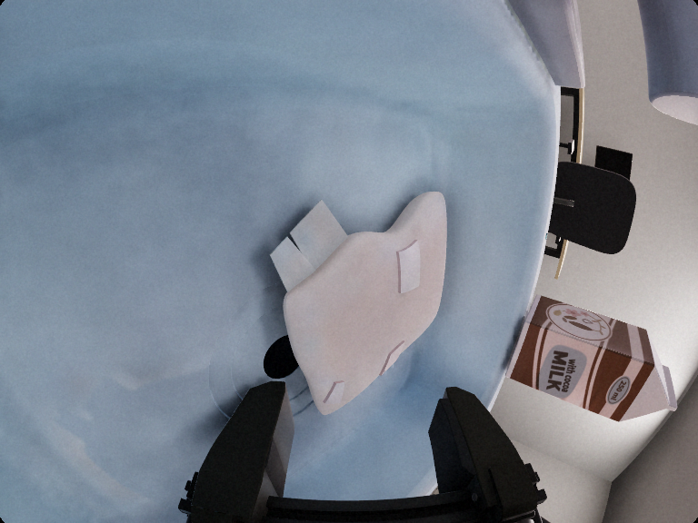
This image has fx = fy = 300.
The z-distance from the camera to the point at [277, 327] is 9.5 cm.
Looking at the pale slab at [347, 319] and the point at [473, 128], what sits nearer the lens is the pale slab at [347, 319].
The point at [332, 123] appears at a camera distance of 8.4 cm.
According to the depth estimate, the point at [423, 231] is 11.3 cm from the camera.
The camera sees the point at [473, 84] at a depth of 7.6 cm.
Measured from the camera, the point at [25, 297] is 3.6 cm away.
